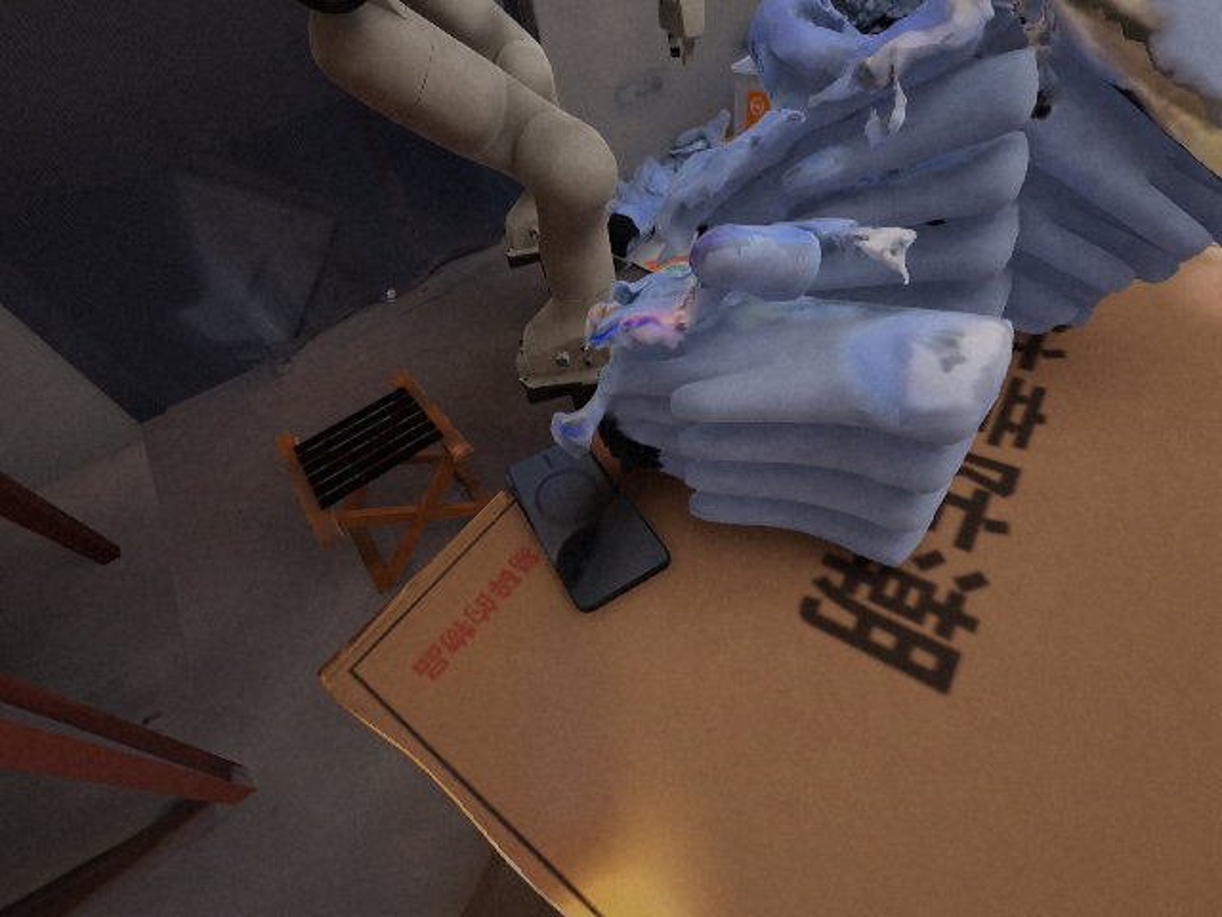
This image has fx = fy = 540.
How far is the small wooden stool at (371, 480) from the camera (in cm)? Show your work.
Physical size ≈ 26.6 cm
Edge pixels: (313, 530), (445, 418)
Size in pixels = √((445 − 313)² + (530 − 418)²) = 173 px
Distance = focal length × physical size / size in pixels = 540 × 26.6 / 173 = 83.0 cm
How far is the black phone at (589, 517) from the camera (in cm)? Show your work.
Physical size ≈ 7.4 cm
Edge pixels: (540, 545), (626, 496)
Size in pixels = √((626 − 540)² + (545 − 496)²) = 99 px
Distance = focal length × physical size / size in pixels = 540 × 7.4 / 99 = 40.4 cm
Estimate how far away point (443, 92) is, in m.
0.601
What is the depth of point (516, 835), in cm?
28.1
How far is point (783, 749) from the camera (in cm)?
28.9
